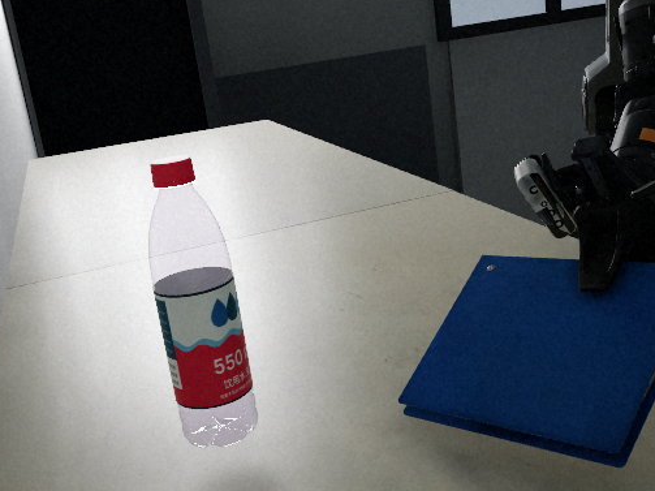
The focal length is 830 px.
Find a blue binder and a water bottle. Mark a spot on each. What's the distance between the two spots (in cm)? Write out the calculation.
Blue binder: pixel (555, 373), depth ≈ 57.5 cm
Water bottle: pixel (173, 254), depth ≈ 61.2 cm
Offset across the image ≈ 28.3 cm
Depth offset = 61.2 − 57.5 = 3.7 cm
Straight-line distance = √(offset across the image² + depth offset²) = √(28.3² + 3.7²) = 28.5 cm
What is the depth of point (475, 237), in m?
1.10
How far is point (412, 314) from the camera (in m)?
0.88
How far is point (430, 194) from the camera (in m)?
1.36
